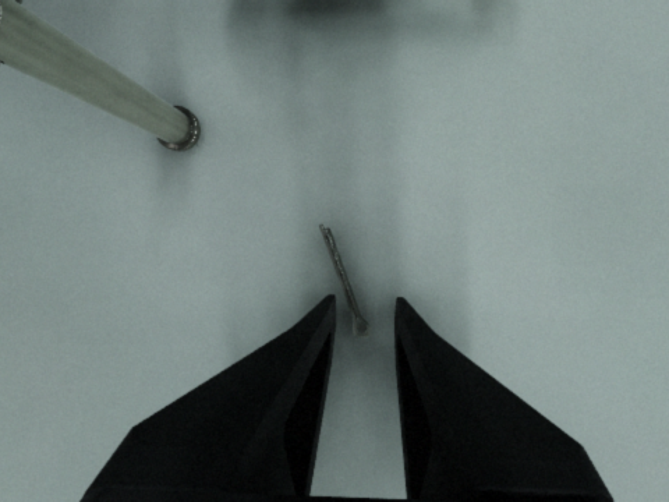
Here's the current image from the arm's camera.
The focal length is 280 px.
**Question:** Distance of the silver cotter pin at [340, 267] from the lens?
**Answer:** The depth of the silver cotter pin at [340, 267] is 11.8 centimeters.

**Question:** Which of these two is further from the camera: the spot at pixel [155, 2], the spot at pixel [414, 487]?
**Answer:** Between the spot at pixel [155, 2] and the spot at pixel [414, 487], the object deeper in the scene is the spot at pixel [155, 2].

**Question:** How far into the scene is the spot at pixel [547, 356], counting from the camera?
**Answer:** The camera is separated from the spot at pixel [547, 356] by 11.2 centimeters.

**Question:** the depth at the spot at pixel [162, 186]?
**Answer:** Seen from the camera, the spot at pixel [162, 186] lies at a depth of 13.1 centimeters.

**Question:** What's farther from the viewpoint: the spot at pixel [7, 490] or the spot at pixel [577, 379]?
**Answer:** Of the spot at pixel [7, 490] and the spot at pixel [577, 379], the one sitting further away is the spot at pixel [7, 490].

